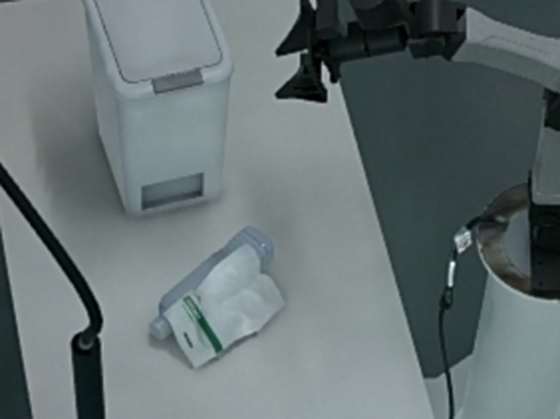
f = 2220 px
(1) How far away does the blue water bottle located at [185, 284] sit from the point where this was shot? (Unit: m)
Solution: 3.47 meters
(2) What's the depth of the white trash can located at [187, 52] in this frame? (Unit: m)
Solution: 3.37 meters
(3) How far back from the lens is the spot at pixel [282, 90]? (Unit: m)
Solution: 3.24 meters
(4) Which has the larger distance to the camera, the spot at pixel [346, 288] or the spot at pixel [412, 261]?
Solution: the spot at pixel [412, 261]
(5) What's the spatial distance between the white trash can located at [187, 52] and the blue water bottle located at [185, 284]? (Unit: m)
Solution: 0.37 meters
